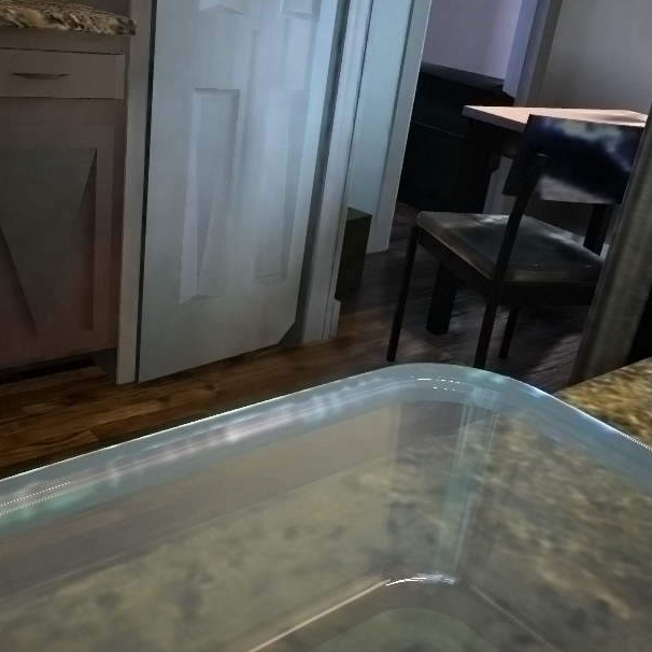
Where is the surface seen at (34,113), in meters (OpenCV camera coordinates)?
(-0.616, -0.450, 1.704)

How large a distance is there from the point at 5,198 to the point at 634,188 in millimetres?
1483

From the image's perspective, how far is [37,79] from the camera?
5.389 ft

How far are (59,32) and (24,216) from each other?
0.397m

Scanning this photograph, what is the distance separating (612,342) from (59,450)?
149.2 centimetres

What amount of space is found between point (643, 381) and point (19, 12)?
1.547 metres

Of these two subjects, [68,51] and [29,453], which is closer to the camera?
[68,51]

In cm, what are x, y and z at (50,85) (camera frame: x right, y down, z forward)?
(-57.6, -50.2, 168.1)

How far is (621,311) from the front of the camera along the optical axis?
0.587 m

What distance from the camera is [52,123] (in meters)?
1.735

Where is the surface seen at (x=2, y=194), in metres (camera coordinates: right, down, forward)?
(-0.691, -0.282, 1.720)

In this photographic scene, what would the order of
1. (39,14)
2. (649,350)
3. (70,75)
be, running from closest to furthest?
1. (649,350)
2. (39,14)
3. (70,75)

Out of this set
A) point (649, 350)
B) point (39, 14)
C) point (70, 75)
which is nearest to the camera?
point (649, 350)

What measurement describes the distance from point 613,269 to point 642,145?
90mm

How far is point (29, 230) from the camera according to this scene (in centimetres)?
179.0

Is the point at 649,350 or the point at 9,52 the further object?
the point at 9,52

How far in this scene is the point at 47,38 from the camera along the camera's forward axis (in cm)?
166.0

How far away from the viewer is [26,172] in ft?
5.689

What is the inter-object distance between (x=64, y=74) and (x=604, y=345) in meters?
1.426

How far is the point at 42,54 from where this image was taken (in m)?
1.646

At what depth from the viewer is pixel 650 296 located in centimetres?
57.2

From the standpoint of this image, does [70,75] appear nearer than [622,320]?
No

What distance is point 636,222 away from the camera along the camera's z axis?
0.568 metres
